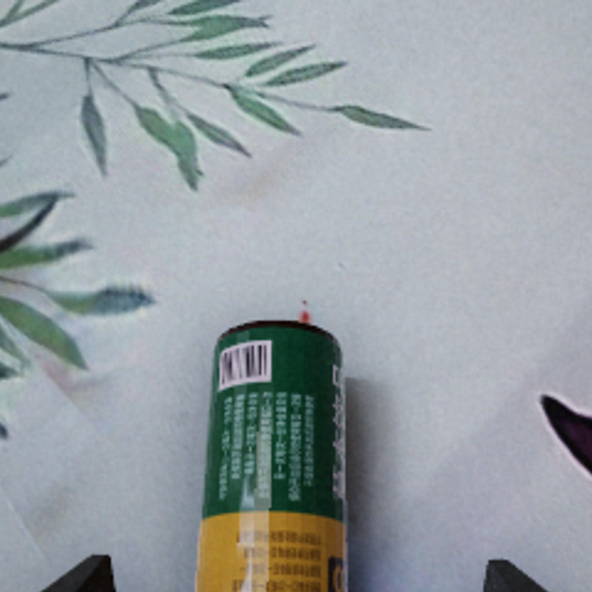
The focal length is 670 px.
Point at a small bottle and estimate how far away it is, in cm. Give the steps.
Pixel: (267, 378)
Endpoints: (202, 489), (344, 489)
Apparent size = 344 - 202 = 142 px
Physical size ≈ 2.4 cm
Depth = focal length * physical size / apparent size = 670 * 2.4 / 142 = 11.3 cm
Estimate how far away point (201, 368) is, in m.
0.141
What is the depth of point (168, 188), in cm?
16.1
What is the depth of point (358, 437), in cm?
13.4
